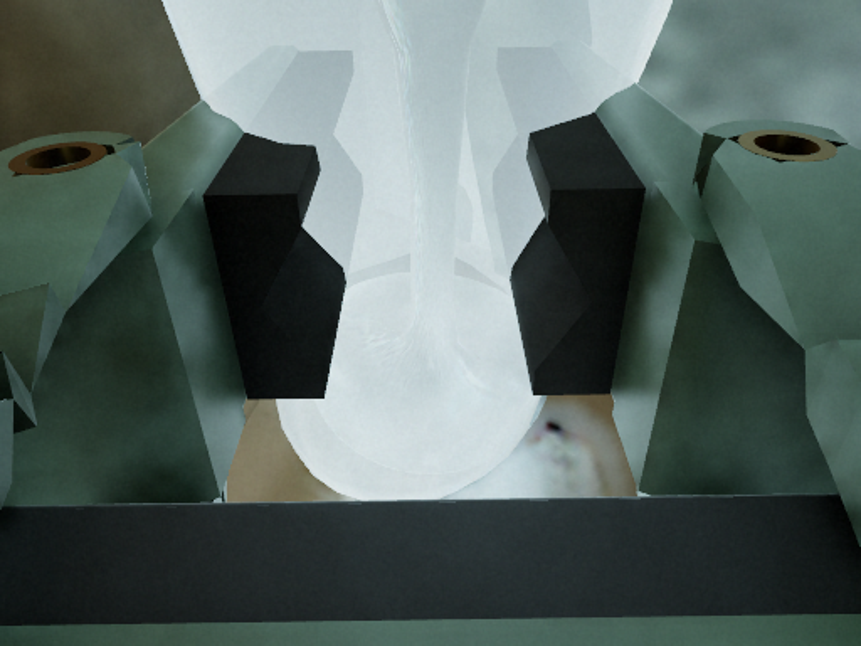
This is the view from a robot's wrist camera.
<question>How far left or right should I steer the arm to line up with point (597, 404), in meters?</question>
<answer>right 0.040 meters</answer>
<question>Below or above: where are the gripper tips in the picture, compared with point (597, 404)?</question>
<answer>above</answer>
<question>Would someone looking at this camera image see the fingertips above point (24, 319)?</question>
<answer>yes</answer>
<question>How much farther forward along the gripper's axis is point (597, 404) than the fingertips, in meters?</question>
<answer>0.022 meters</answer>
